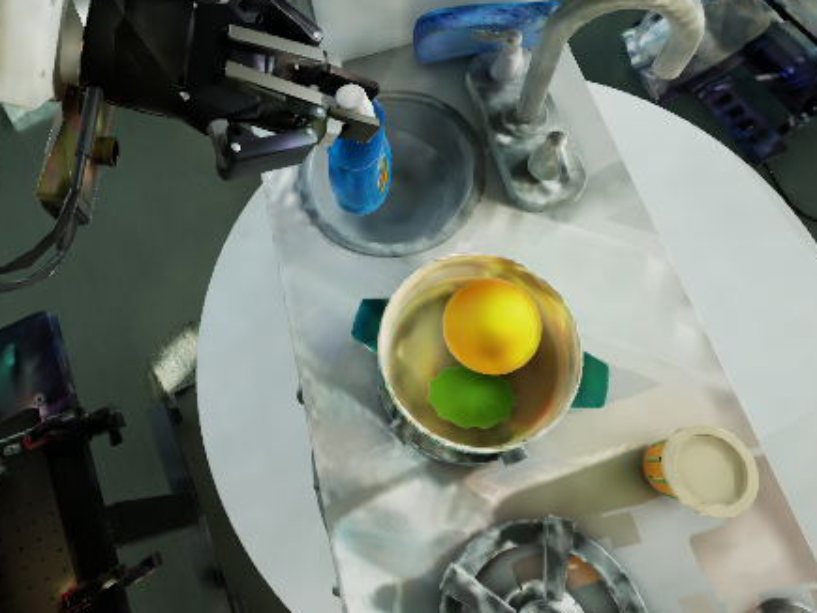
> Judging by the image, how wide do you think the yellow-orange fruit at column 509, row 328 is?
Probably around 2.4 inches.
